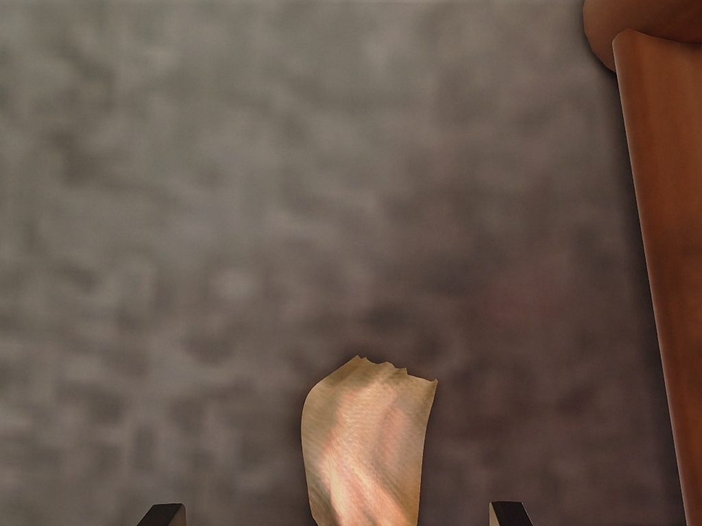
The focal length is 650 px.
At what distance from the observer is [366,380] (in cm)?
19.1

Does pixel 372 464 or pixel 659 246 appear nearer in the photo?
pixel 659 246

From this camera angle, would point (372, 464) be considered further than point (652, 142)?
Yes

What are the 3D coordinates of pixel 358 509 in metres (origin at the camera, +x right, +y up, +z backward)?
(0.002, -0.072, -0.190)

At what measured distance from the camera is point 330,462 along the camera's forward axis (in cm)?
19.4

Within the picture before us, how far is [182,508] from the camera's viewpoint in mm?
147

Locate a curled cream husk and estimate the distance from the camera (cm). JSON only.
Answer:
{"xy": [349, 476], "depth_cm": 19.0}

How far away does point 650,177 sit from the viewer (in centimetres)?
16.6

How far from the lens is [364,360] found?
19.4 cm

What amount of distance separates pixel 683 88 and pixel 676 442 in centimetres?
9.3

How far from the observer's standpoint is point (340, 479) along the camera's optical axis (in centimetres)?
19.0

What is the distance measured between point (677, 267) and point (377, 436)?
0.306 ft

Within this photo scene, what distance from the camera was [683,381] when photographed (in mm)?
167

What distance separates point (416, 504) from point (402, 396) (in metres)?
0.035

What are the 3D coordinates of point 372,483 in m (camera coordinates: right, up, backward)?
(0.006, -0.064, -0.191)

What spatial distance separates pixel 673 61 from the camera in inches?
6.12
